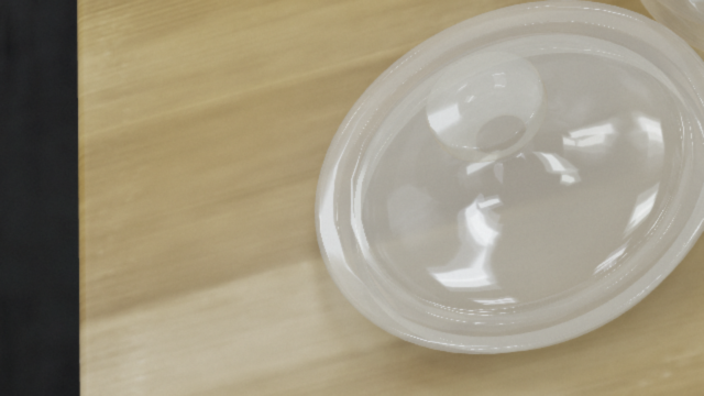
[INFO] pixel (697,300) distance from viewpoint (metres): 0.580
[INFO] pixel (222,259) distance from viewpoint (metres): 0.630
[INFO] pixel (80,309) distance from viewpoint (metres): 0.636
[INFO] the translucent round lid at pixel (459,201) distance from viewpoint (metres): 0.594
[INFO] pixel (353,66) distance from viewpoint (metres): 0.651
